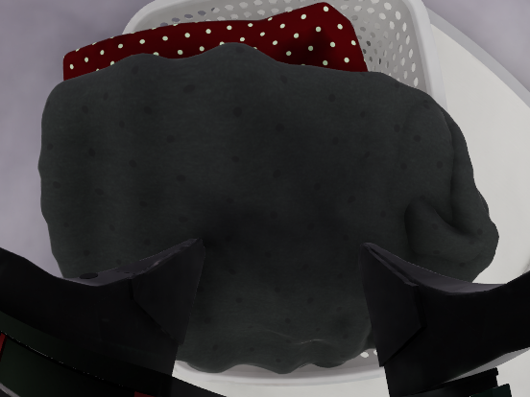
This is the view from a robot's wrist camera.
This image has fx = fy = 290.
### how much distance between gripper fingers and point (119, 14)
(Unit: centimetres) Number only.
27.5

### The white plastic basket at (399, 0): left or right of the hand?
right

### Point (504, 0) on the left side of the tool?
Nope

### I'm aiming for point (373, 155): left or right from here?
right

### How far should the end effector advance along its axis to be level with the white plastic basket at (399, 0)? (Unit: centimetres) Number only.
16.6

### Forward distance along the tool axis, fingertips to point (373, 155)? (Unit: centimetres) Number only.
4.6

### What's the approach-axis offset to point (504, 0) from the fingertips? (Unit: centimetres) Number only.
18.3

